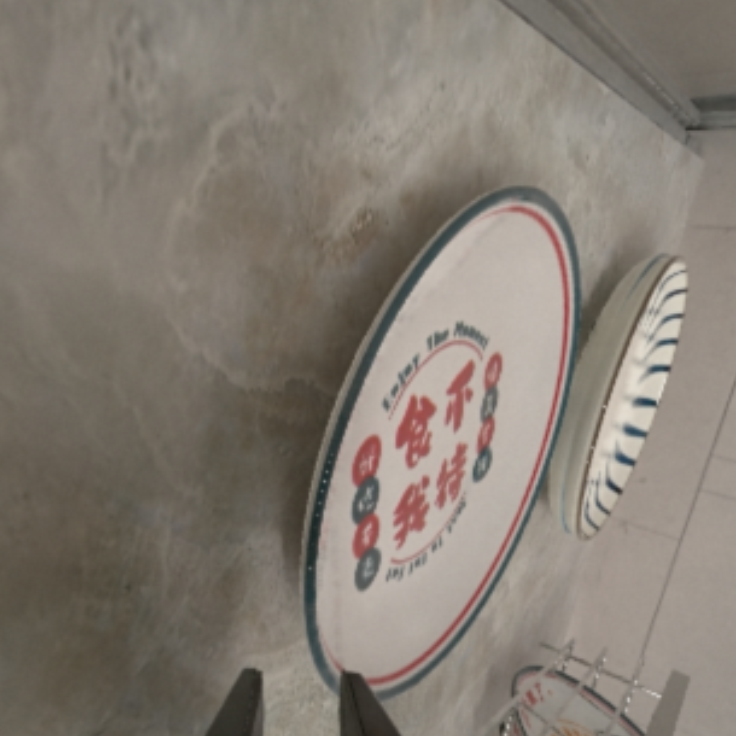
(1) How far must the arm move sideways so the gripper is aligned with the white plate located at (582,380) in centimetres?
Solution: right by 16.6cm
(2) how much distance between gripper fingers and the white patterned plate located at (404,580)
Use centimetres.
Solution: 12.4cm
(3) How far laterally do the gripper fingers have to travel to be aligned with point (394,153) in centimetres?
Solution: right by 2.8cm
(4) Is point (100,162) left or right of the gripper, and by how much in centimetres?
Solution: left by 3.8cm
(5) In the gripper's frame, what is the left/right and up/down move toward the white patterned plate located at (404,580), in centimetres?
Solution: right by 4.6cm; down by 4.9cm
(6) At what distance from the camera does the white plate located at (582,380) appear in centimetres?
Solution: 32.6cm
